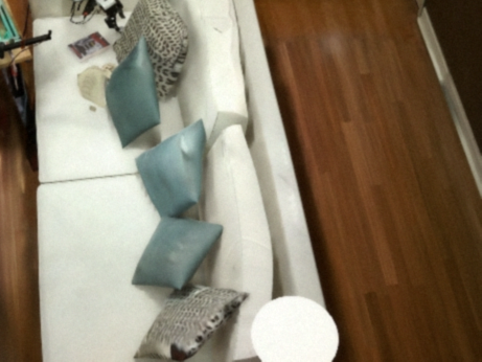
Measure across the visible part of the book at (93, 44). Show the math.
True span ≈ 18.1 cm
Edge pixels: (72, 55), (105, 38)
Apparent span = √((105 - 72)² + (55 - 38)²) = 37 px
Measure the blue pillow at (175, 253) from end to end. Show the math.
True span ≈ 30.1 cm
Edge pixels: (158, 286), (194, 219)
Apparent span = √((194 - 158)² + (286 - 219)²) = 76 px
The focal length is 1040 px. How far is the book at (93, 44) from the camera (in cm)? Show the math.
Depth = focal length · true span / apparent span = 1040 · 18.1 / 37 = 508.8 cm
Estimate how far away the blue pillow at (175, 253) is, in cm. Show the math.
Depth = focal length · true span / apparent span = 1040 · 30.1 / 76 = 411.9 cm
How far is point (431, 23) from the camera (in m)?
5.43
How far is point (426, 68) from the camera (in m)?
5.39
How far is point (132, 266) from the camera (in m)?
4.22
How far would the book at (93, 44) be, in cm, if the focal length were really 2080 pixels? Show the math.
Depth = focal length · true span / apparent span = 2080 · 18.1 / 37 = 1017.5 cm
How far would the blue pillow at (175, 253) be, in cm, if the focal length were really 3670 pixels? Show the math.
Depth = focal length · true span / apparent span = 3670 · 30.1 / 76 = 1453.5 cm
